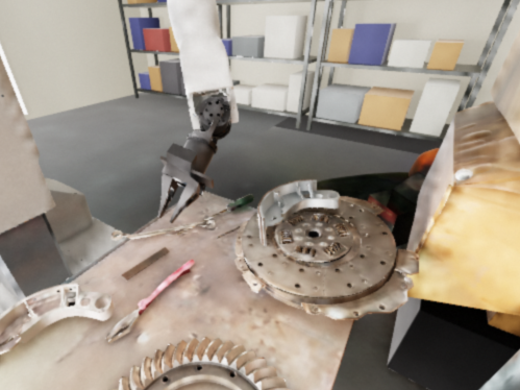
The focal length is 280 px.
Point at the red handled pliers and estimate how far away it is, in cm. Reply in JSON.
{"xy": [132, 319], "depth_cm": 50.8}
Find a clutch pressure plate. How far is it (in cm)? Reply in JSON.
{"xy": [342, 308], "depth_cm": 45.9}
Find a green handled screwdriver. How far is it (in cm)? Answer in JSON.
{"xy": [234, 205], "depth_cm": 79.5}
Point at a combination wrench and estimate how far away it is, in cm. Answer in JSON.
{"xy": [154, 233], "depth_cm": 71.5}
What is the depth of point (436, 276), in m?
0.590
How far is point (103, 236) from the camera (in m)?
0.889
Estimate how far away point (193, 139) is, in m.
0.527
